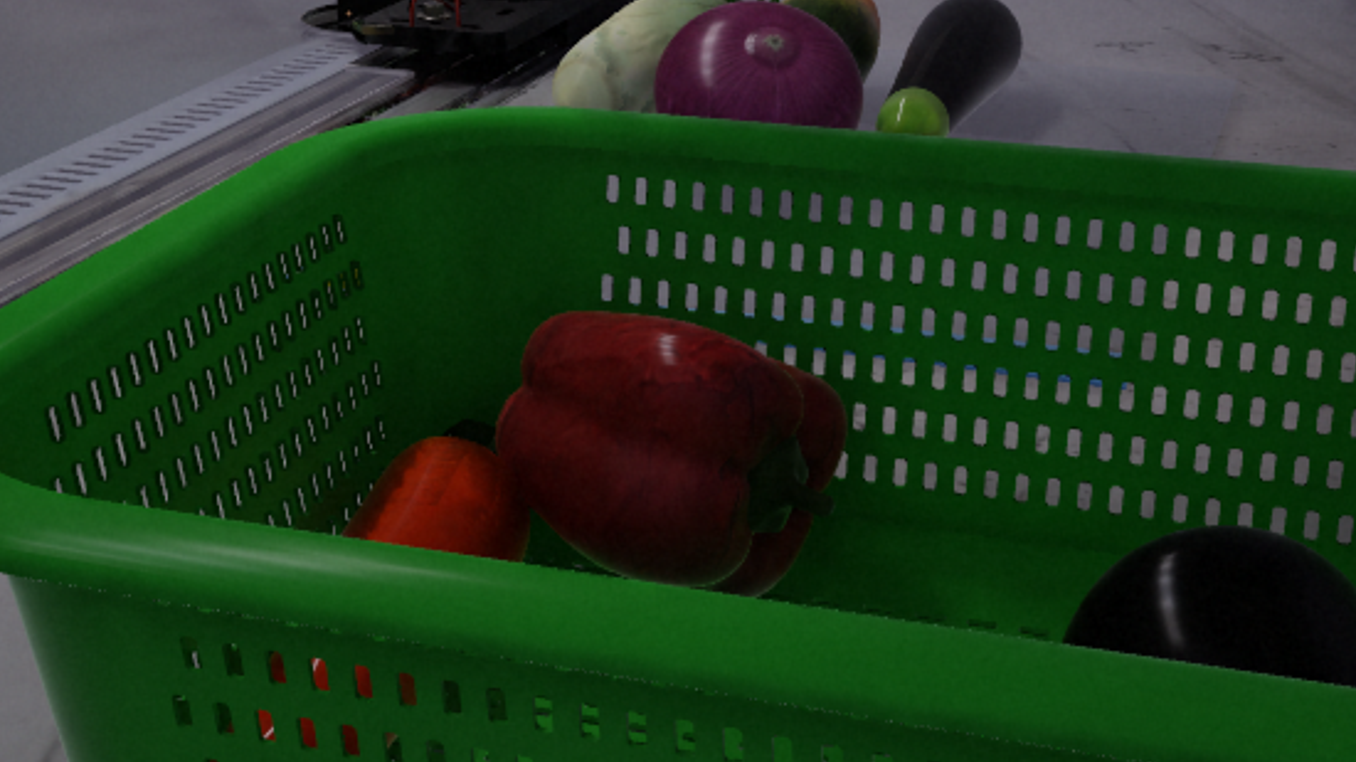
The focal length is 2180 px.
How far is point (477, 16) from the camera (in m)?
1.004
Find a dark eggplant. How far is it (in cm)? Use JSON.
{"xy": [965, 40], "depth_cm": 86.9}
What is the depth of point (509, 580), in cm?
29.3
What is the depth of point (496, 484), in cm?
47.5
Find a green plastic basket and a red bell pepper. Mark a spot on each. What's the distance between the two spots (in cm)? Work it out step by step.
Green plastic basket: at (104, 600), depth ≈ 33.1 cm
Red bell pepper: at (713, 479), depth ≈ 45.3 cm
Difference across the image ≈ 10.0 cm
Depth difference = 45.3 - 33.1 = 12.2 cm
Distance = √(difference across the image² + depth difference²) = √(10.0² + 12.2²) = 15.8 cm
